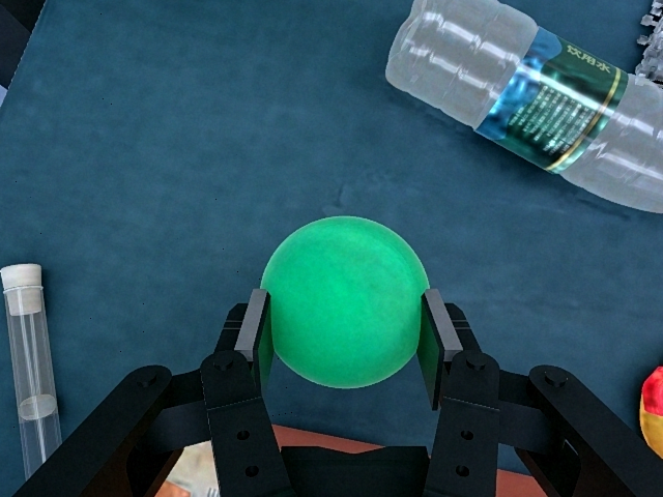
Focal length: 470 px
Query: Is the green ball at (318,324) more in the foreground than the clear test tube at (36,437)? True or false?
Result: true
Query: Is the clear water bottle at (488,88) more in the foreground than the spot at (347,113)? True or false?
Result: true
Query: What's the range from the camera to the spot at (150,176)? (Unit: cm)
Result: Roughly 29.2 cm.
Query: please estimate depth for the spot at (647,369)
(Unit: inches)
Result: The camera is 11.0 in from the spot at (647,369).
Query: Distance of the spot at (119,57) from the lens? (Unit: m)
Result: It's 0.303 m away.
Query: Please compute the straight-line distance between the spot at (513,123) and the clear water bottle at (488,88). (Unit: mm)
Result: They're about 24 mm apart.
